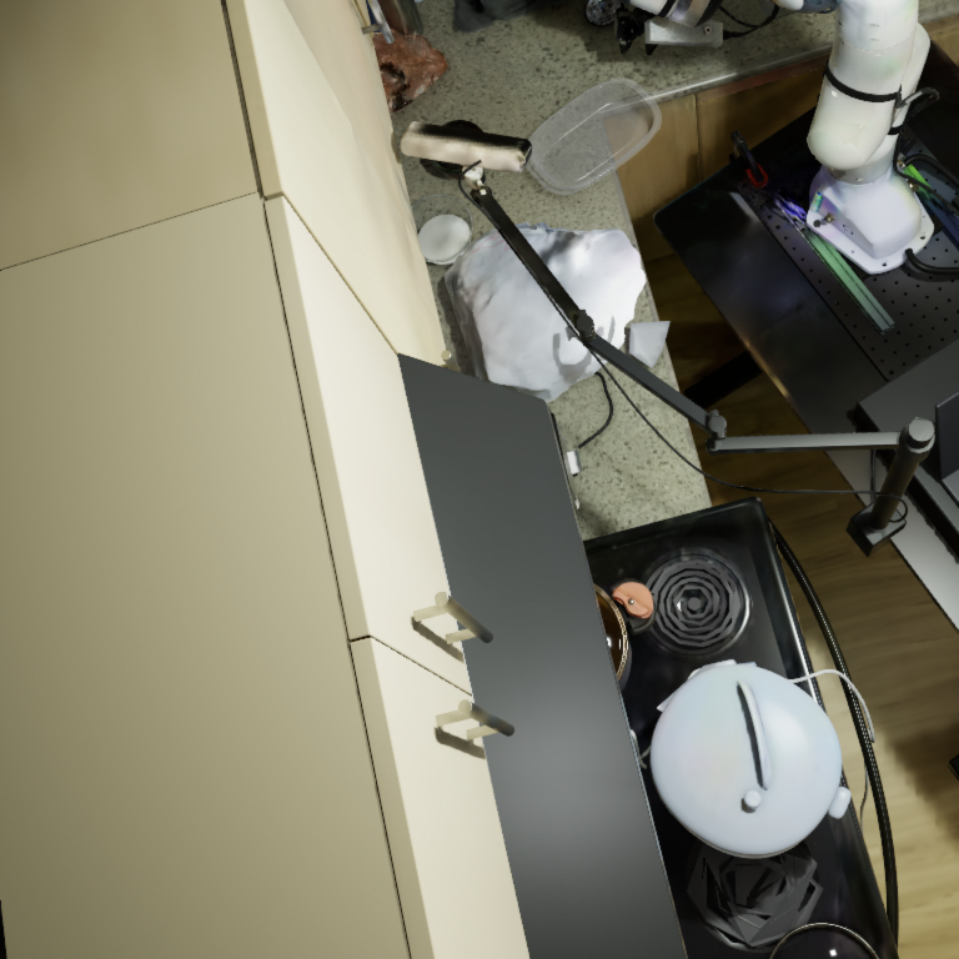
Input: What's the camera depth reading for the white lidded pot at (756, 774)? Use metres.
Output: 1.93 m
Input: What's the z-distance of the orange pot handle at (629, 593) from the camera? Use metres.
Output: 2.14 m
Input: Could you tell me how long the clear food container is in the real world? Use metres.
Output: 0.25 m
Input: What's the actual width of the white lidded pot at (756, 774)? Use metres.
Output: 0.26 m
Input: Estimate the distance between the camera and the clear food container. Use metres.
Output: 2.59 m
